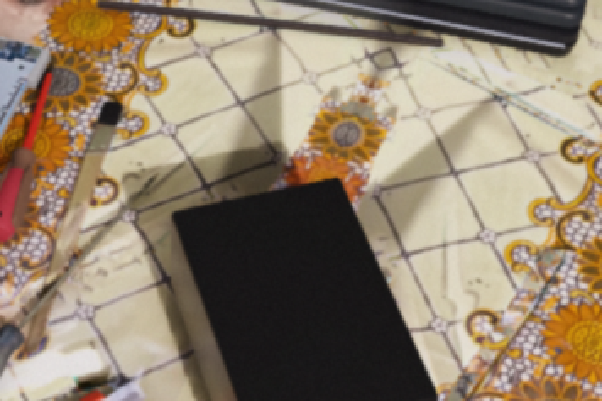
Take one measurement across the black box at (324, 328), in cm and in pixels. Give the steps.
True size ≈ 14.7 cm
Endpoints: (201, 371), (397, 304)
Size in the image = √((397 - 201)² + (371 - 304)²) = 207 px
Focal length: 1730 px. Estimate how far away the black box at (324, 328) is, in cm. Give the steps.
Depth = focal length × true size / size in the image = 1730 × 14.7 / 207 = 122.9 cm
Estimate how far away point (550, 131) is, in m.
1.408
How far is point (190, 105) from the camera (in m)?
1.436
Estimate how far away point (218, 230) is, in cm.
123.4
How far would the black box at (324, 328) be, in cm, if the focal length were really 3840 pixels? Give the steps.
Depth = focal length × true size / size in the image = 3840 × 14.7 / 207 = 272.7 cm
